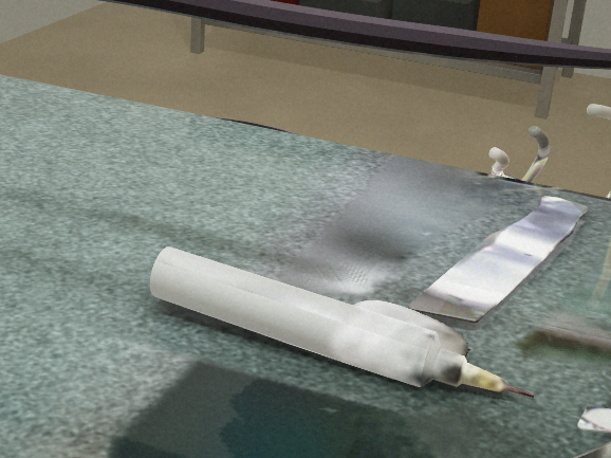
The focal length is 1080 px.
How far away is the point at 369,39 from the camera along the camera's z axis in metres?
0.30

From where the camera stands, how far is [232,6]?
0.31 metres

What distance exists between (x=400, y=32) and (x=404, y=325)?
0.08 m

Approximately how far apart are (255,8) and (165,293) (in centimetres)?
8.7

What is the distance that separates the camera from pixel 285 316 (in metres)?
0.31

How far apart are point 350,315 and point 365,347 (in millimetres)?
10

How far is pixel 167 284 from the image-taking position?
320 millimetres

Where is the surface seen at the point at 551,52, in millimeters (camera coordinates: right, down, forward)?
(61, -44, 270)

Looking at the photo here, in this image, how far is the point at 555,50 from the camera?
0.27 meters

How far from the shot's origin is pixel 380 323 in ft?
0.99

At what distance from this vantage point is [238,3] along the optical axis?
12.20 inches

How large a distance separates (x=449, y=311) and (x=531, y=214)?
0.09 meters

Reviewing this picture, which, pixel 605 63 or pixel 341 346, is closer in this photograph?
pixel 605 63

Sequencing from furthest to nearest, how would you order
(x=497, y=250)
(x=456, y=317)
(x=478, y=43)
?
(x=497, y=250)
(x=456, y=317)
(x=478, y=43)

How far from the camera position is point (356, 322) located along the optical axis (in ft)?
0.99

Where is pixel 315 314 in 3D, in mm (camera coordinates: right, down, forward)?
(3, 24, 306)
